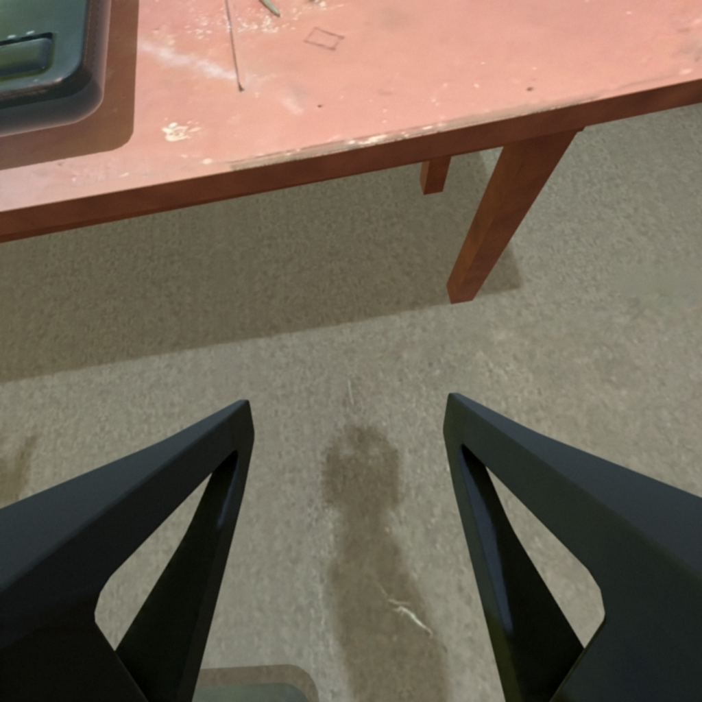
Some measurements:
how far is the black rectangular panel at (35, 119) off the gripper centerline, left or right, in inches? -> Left by 8.0 inches
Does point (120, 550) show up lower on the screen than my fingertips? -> Yes
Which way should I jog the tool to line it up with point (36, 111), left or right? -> Left
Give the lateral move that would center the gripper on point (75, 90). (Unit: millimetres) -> Left by 167 millimetres
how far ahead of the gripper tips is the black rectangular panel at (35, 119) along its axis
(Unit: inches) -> 7.4 inches
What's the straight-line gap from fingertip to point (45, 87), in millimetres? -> 272 millimetres
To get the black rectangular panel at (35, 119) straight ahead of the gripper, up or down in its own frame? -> Up
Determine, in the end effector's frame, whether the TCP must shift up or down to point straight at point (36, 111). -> Up
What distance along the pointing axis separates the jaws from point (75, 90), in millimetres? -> 181 millimetres
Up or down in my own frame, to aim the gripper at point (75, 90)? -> Up
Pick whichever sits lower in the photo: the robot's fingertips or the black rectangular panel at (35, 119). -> The robot's fingertips
